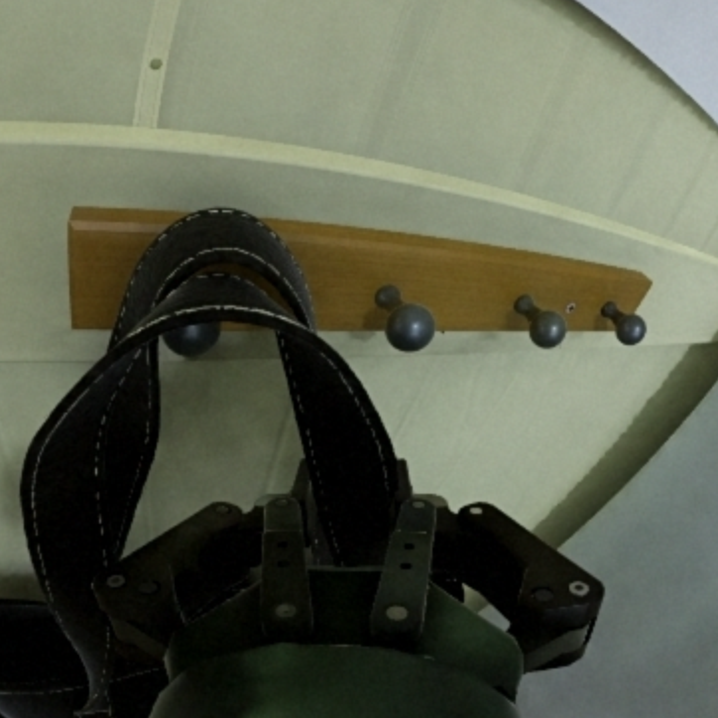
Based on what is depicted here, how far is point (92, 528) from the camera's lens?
0.139 m

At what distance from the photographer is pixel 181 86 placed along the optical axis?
0.134 m

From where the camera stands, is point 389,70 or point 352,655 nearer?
point 352,655

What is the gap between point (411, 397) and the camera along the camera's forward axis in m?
0.304

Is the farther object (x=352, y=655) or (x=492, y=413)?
(x=492, y=413)

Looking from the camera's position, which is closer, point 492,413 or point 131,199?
point 131,199

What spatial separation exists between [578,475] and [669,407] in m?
0.173

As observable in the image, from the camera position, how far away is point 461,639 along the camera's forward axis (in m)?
0.096

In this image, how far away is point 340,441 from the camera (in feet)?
0.497

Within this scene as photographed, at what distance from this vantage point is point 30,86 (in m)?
0.111

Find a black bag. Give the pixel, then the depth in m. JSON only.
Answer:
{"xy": [70, 500], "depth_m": 0.127}

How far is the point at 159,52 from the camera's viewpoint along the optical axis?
123mm

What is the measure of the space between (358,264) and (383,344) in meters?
0.063

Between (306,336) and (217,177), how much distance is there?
78mm

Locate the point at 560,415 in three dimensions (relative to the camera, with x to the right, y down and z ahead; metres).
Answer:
(0.189, 0.055, 0.423)

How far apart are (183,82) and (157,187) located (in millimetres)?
37

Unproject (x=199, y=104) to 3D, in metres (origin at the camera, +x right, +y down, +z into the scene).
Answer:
(-0.055, -0.086, 0.141)

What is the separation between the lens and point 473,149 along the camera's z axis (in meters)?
0.194
